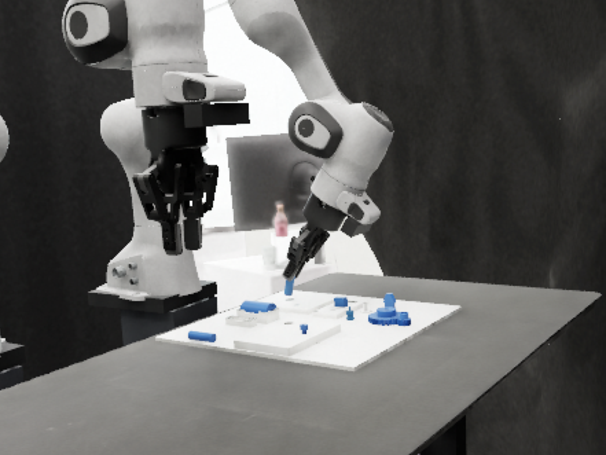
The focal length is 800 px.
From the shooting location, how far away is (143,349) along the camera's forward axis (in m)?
1.278

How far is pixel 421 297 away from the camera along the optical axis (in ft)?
5.044

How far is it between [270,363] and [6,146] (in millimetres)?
527

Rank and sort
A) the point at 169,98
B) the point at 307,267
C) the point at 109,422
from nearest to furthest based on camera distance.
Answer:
the point at 169,98
the point at 109,422
the point at 307,267

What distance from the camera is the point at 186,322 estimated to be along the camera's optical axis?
1569 mm

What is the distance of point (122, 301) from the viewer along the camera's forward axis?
1.579 meters

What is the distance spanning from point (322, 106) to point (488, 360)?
528mm

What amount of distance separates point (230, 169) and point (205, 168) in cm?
200.0

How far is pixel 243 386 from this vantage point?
1075 mm

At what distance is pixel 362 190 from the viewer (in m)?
1.412

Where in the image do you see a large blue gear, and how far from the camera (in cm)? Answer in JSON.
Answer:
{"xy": [374, 318], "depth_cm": 133.8}

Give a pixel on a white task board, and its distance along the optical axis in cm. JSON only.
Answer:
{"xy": [359, 341], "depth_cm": 124.0}

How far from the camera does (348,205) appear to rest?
1397mm

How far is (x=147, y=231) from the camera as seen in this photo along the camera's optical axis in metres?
1.558

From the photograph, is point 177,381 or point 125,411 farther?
point 177,381

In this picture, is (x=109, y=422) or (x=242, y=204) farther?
(x=242, y=204)

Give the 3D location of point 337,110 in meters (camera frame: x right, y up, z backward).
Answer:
(0.059, 0.202, -1.385)

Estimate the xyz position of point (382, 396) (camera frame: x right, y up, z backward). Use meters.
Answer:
(0.101, -0.214, -1.011)

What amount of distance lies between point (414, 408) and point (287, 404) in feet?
0.517
